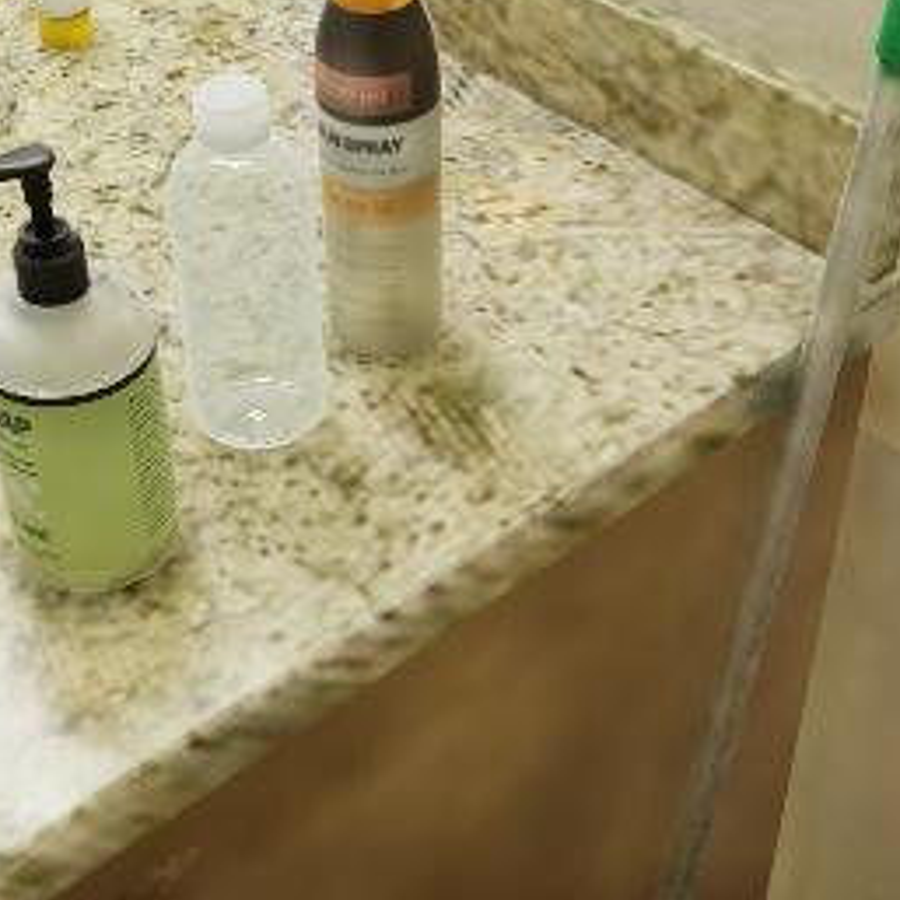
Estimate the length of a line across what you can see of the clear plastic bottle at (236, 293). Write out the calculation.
Actual span ≈ 5.6 cm
Opposite edges: (178, 299), (318, 286)
Apparent span = √((318 − 178)² + (299 − 286)²) = 141 px
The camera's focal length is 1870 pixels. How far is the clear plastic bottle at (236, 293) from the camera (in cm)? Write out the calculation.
Distance = focal length × actual span ÷ apparent span = 1870 × 5.6 ÷ 141 = 74.3 cm
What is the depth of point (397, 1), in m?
0.73
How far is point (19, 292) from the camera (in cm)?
67.0
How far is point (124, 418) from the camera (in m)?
0.68
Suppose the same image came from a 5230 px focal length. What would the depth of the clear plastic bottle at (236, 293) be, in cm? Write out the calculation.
Distance = focal length × actual span ÷ apparent span = 5230 × 5.6 ÷ 141 = 207.7 cm
